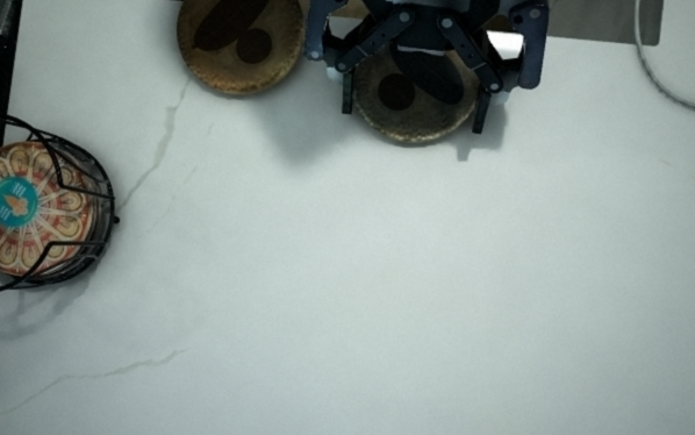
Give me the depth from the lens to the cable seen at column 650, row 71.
About 18.1 inches.
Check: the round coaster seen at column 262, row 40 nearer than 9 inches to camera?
No.
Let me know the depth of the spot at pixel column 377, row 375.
18.6 inches.
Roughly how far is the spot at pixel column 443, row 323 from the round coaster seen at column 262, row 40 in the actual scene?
Looks like 10.1 inches.
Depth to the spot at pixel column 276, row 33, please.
18.8 inches from the camera.
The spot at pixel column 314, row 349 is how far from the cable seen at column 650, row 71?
I get 12.8 inches.
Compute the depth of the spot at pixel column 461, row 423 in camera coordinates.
I'd say 18.3 inches.
